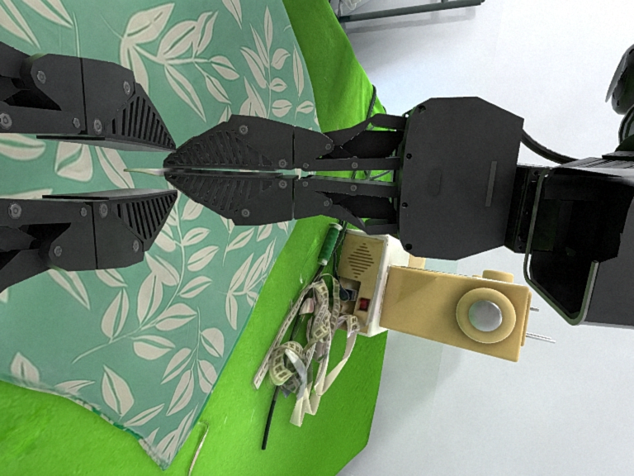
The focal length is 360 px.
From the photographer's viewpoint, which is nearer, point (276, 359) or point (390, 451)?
point (276, 359)

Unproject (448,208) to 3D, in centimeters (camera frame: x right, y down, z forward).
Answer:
(6.7, -1.5, 18.4)

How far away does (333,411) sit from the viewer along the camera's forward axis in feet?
2.36

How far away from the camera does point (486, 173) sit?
0.18 meters

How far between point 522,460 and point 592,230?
0.98 metres

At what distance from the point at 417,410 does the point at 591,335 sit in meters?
0.47

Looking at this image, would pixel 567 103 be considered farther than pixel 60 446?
Yes

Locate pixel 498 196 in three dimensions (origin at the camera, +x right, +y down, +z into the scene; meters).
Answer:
(0.090, -0.021, 0.180)

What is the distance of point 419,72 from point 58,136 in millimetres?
1367

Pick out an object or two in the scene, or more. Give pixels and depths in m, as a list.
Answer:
- green thread spool [327,246]: 0.547 m
- cream measuring tape [299,357]: 0.480 m

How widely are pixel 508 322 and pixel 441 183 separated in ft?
1.29

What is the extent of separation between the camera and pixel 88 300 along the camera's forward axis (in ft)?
0.78

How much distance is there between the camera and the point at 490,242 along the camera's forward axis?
0.609ft

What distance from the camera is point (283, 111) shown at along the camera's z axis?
0.41 metres

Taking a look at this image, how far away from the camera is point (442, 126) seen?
17.4 centimetres

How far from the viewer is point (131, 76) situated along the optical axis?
0.482 ft

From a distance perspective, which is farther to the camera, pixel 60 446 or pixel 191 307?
pixel 191 307

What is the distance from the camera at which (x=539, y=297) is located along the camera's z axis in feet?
3.13
